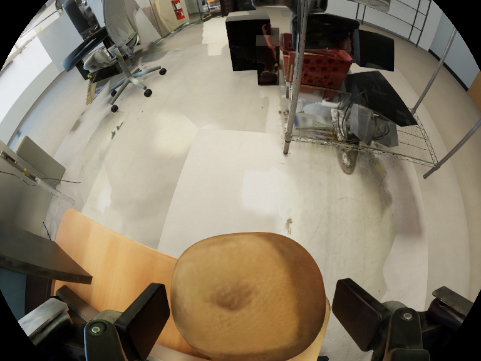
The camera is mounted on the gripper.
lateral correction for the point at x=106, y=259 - left by 12.8 cm
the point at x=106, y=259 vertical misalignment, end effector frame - down by 1.1 cm
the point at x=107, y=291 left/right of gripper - left
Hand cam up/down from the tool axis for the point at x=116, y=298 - down
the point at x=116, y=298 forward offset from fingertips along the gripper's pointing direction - 1.7 cm
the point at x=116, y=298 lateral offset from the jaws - left by 11.1 cm
